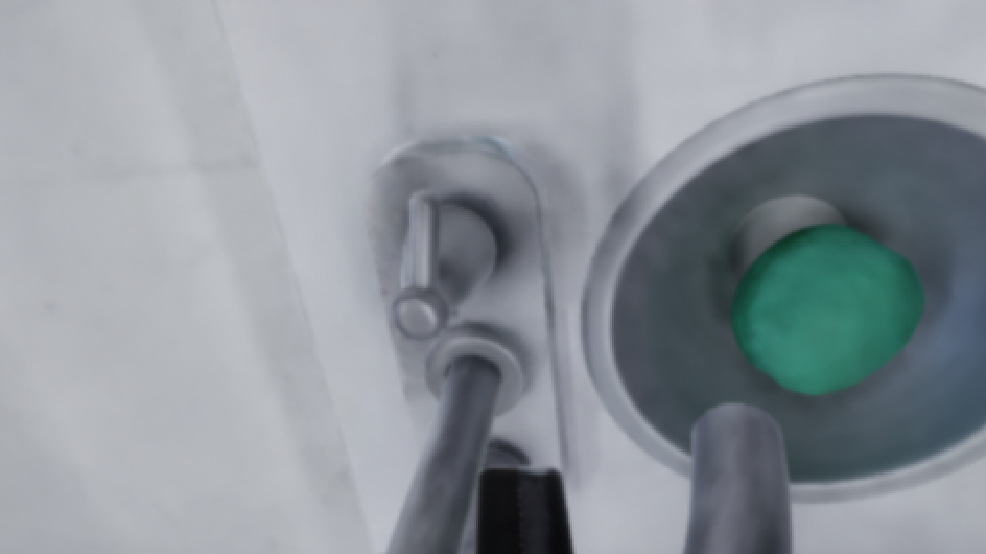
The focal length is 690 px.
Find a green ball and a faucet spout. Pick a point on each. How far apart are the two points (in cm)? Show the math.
Green ball: pixel (815, 295), depth ≈ 23.8 cm
Faucet spout: pixel (740, 498), depth ≈ 12.8 cm
Offset across the image ≈ 8.1 cm
Depth offset = 23.8 − 12.8 = 11.0 cm
Straight-line distance = √(offset across the image² + depth offset²) = √(8.1² + 11.0²) = 13.7 cm
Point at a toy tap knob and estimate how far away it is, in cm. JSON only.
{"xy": [423, 302], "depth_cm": 17.8}
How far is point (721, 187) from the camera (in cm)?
26.6
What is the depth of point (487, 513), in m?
0.091
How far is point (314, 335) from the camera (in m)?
0.271
